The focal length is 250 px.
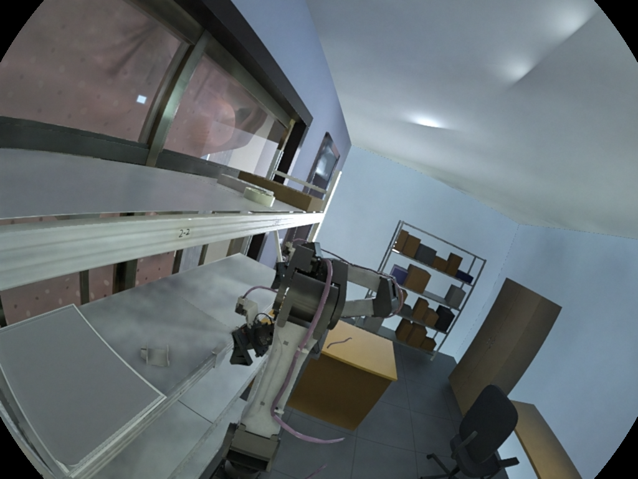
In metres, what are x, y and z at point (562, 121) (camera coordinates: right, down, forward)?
(1.371, -0.660, 0.819)

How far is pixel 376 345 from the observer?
6.959 ft

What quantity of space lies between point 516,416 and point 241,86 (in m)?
2.462

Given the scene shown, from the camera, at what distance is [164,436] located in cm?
68.0

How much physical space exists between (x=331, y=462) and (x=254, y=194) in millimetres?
2032

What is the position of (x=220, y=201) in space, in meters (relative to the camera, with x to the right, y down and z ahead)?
(-0.212, -0.083, 0.511)

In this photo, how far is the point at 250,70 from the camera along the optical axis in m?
0.984

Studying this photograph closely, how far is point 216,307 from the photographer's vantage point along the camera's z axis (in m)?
0.853

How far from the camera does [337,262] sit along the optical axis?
1.329 feet

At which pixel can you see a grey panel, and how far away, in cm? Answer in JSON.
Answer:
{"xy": [61, 347], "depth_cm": 32.2}

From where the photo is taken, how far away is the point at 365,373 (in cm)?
173.8

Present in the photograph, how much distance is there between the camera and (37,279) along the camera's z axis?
0.116 meters

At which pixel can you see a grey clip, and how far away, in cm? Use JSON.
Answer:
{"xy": [160, 359], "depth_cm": 50.1}

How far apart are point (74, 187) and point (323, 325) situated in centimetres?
38.0

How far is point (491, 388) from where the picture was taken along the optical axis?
1.269 metres

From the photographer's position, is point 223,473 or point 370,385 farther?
point 370,385

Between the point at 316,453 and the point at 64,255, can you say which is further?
the point at 316,453

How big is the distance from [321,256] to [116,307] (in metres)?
0.742

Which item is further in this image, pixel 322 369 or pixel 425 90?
pixel 322 369
